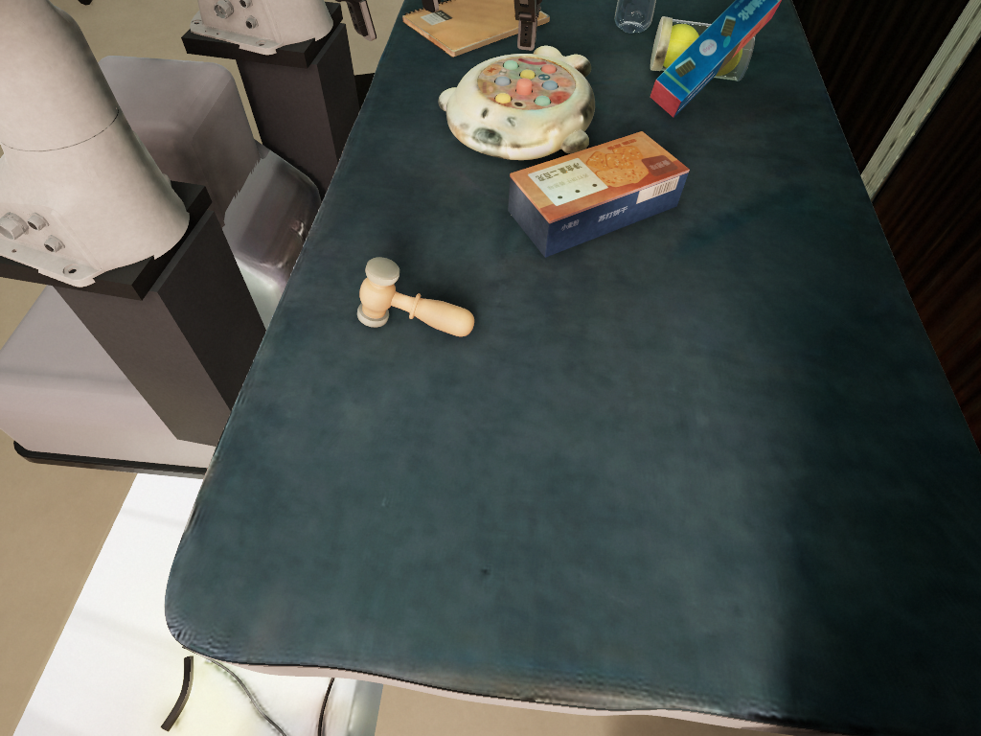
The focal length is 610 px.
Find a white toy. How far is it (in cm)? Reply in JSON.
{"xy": [544, 84], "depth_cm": 84.2}
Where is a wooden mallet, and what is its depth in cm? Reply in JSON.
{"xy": [376, 294], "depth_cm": 60.8}
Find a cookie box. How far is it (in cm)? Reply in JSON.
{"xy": [738, 23], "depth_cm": 85.4}
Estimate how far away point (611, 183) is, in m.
0.712
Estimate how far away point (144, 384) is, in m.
0.863
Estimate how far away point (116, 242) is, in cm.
64.4
